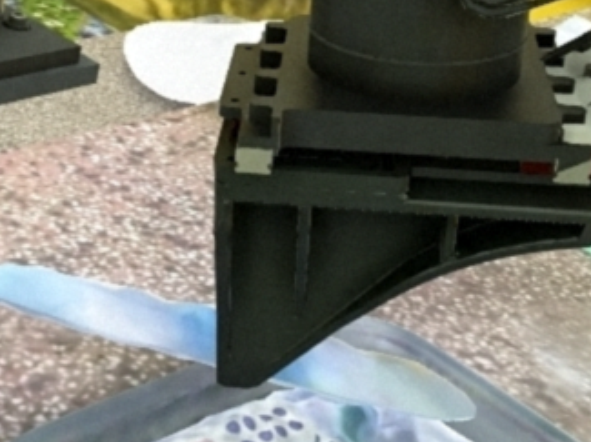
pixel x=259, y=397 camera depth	458 mm
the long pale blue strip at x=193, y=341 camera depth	379 mm
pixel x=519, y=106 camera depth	320 mm
